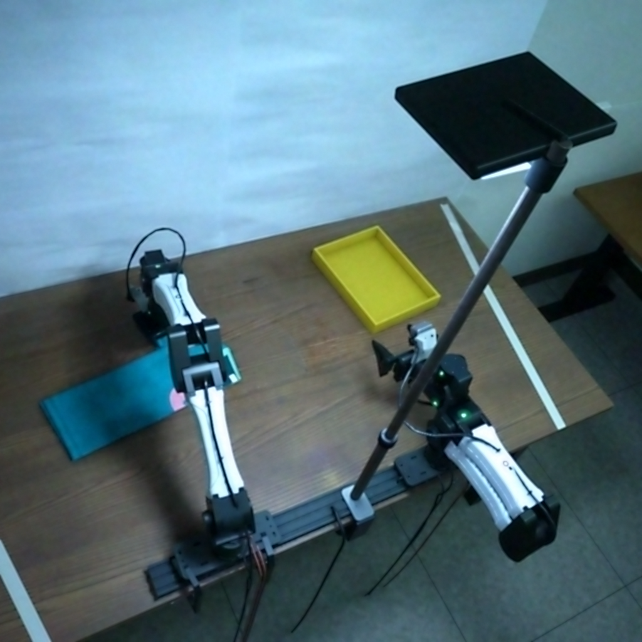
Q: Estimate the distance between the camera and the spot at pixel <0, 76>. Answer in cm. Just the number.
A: 123
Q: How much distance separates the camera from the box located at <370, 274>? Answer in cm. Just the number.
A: 189
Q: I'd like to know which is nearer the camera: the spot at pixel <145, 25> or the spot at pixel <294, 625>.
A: spot at pixel <145, 25>
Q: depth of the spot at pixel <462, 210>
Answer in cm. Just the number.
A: 233
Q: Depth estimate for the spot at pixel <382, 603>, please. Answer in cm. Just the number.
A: 209
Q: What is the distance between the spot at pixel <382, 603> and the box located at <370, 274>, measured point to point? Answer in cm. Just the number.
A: 101
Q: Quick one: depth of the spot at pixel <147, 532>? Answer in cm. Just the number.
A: 136
